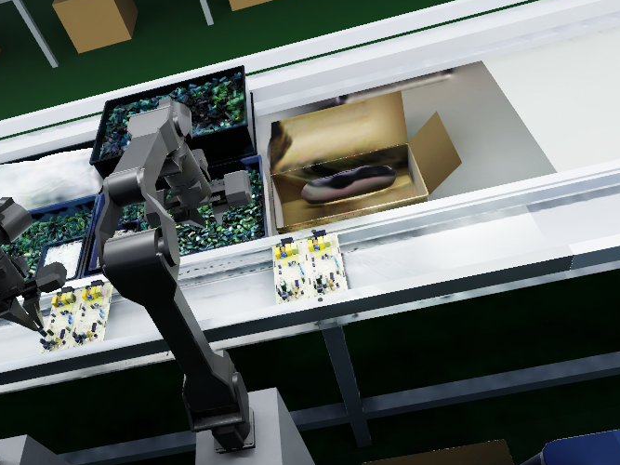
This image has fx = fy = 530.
**Question:** What's the z-distance of the point at 609,405 from the camera?
**Answer:** about 1.42 m

**Question:** Estimate the distance from the camera to the cream circuit board at 85,307.
**Answer:** about 1.00 m

**Question:** Depth estimate for the metal rail at 234,255, please.
**Answer:** about 1.03 m

**Question:** Measured from the camera, is the point at 38,397 farther than the point at 89,151?
**Answer:** yes

**Question:** Is the separation between the dark capacitor bin at 252,162 and the camera under 3 m?
**Answer:** yes

